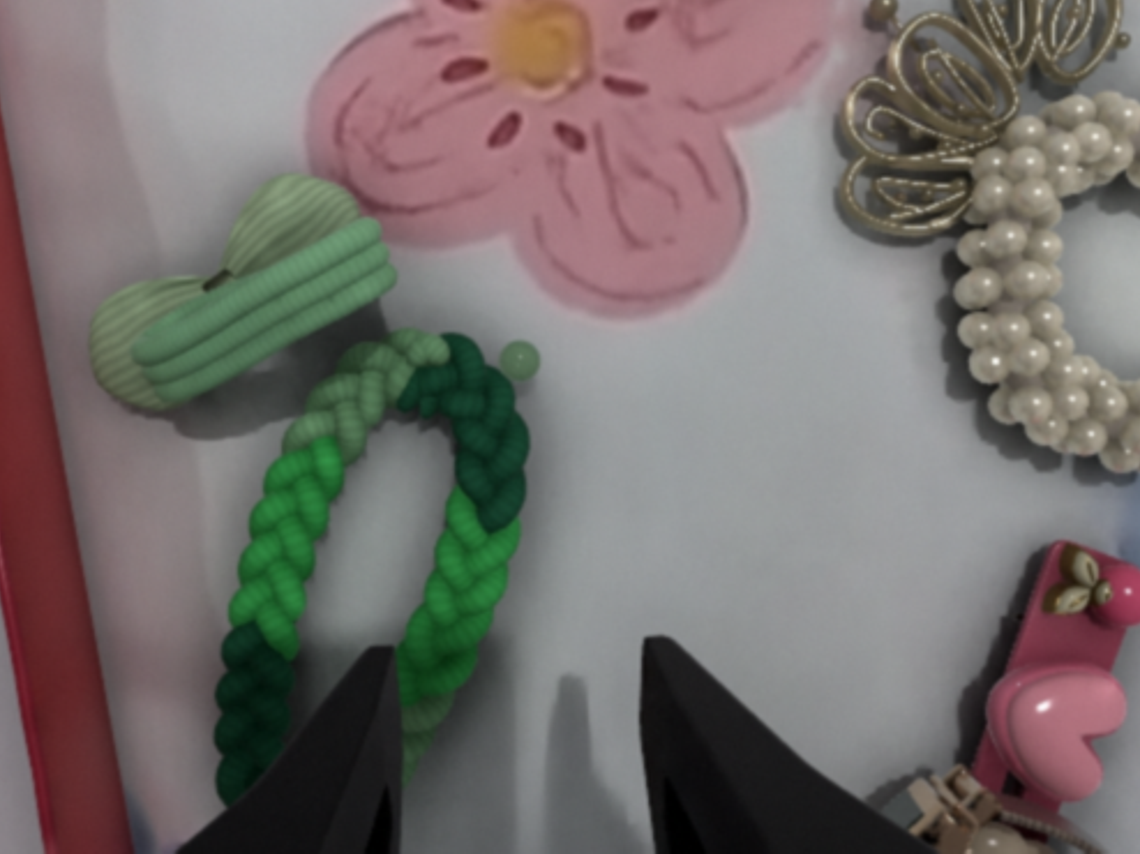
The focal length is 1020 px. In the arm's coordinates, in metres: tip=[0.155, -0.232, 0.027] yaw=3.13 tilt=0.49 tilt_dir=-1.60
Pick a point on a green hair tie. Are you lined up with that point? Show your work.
Green hair tie: pixel (227, 326)
Spot straight below the gripper: (506, 604)
Offset right in the picture: about -0.037 m
Offset up in the picture: about 0.044 m
Picture right, in the arm's axes = (cos(yaw), sin(yaw)) = (cos(3.13), sin(3.13)) = (-1.000, 0.012)
Picture up, in the arm's axes = (-sin(yaw), cos(yaw)) = (-0.012, -1.000)
Move = offset right * picture right + offset up * picture up = -0.037 * (-1.000, 0.012) + 0.044 * (-0.012, -1.000) = (0.036, -0.044) m
Target = tip + move = (0.155, -0.232) + (0.036, -0.044) = (0.191, -0.276) m
Distance to move = sqrt(0.036^2 + (-0.044)^2) = 0.057 m
Lined up (within 0.02 m)? 0.057 >= 0.02, so no
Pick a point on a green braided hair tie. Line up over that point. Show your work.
Green braided hair tie: pixel (273, 580)
Spot straight below the gripper: (506, 604)
Offset right in the picture: about -0.036 m
Offset up in the picture: about 0.007 m
Picture right, in the arm's axes = (cos(yaw), sin(yaw)) = (cos(3.13), sin(3.13)) = (-1.000, 0.012)
Picture up, in the arm's axes = (-sin(yaw), cos(yaw)) = (-0.012, -1.000)
Move = offset right * picture right + offset up * picture up = -0.036 * (-1.000, 0.012) + 0.007 * (-0.012, -1.000) = (0.036, -0.007) m
Target = tip + move = (0.155, -0.232) + (0.036, -0.007) = (0.191, -0.239) m
Distance to move = sqrt(0.036^2 + (-0.007)^2) = 0.037 m
Lined up before the move (within 0.02 m)? 0.037 >= 0.02, so no
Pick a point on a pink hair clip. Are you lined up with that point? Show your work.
Pink hair clip: pixel (1065, 608)
Spot straight below the gripper: (506, 604)
Offset right in the picture: about 0.084 m
Offset up in the picture: about -0.001 m
Picture right, in the arm's axes = (cos(yaw), sin(yaw)) = (cos(3.13), sin(3.13)) = (-1.000, 0.012)
Picture up, in the arm's axes = (-sin(yaw), cos(yaw)) = (-0.012, -1.000)
Move = offset right * picture right + offset up * picture up = 0.084 * (-1.000, 0.012) + (-0.001) * (-0.012, -1.000) = (-0.084, 0.002) m
Target = tip + move = (0.155, -0.232) + (-0.084, 0.002) = (0.071, -0.230) m
Distance to move = sqrt((-0.084)^2 + 0.002^2) = 0.084 m
Lined up (within 0.02 m)? 0.084 >= 0.02, so no
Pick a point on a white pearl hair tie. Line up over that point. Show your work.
White pearl hair tie: pixel (1062, 386)
Spot straight below the gripper: (506, 604)
Offset right in the picture: about 0.084 m
Offset up in the picture: about 0.032 m
Picture right, in the arm's axes = (cos(yaw), sin(yaw)) = (cos(3.13), sin(3.13)) = (-1.000, 0.012)
Picture up, in the arm's axes = (-sin(yaw), cos(yaw)) = (-0.012, -1.000)
Move = offset right * picture right + offset up * picture up = 0.084 * (-1.000, 0.012) + 0.032 * (-0.012, -1.000) = (-0.084, -0.031) m
Target = tip + move = (0.155, -0.232) + (-0.084, -0.031) = (0.071, -0.263) m
Distance to move = sqrt((-0.084)^2 + (-0.031)^2) = 0.090 m
Lined up before the move (within 0.02 m)? 0.090 >= 0.02, so no
